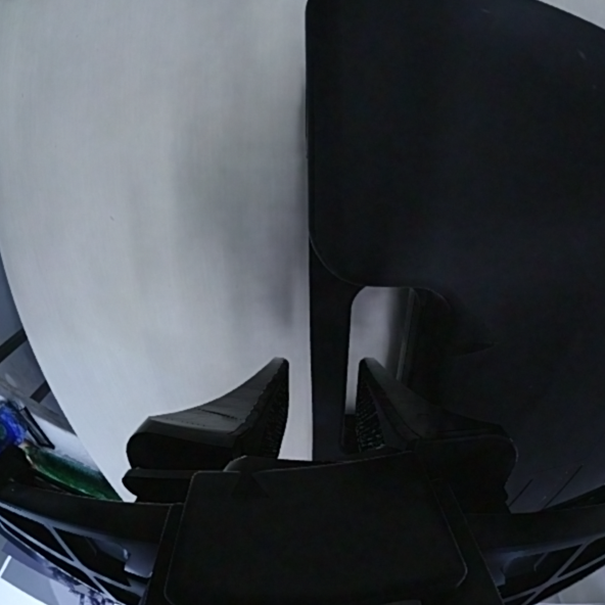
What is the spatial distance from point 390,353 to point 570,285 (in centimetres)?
9.6

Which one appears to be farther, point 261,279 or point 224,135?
point 261,279

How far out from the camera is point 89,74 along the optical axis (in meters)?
0.104

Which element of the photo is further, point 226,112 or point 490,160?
point 226,112

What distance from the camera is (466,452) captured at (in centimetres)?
5.0

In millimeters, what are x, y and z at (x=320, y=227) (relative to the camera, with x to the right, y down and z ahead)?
(4, -17, 74)

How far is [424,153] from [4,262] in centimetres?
26.1

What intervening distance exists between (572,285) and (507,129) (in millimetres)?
50

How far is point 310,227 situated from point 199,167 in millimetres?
75

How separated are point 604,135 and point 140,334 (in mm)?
219

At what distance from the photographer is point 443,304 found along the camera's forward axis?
0.086 meters

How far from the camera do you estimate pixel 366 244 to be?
73 millimetres

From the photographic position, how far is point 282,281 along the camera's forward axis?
0.473 feet

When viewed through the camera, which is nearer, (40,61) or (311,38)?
(311,38)

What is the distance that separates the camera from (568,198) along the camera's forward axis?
0.060 meters

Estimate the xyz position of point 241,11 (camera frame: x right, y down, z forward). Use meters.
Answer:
(-0.026, -0.114, 0.090)

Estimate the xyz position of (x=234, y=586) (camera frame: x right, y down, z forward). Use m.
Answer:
(-0.005, 0.021, 0.017)

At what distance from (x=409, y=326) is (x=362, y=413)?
37mm

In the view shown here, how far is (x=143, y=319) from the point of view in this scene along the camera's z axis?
16.4 centimetres

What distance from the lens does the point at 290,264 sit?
0.458 feet

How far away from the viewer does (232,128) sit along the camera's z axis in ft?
0.375
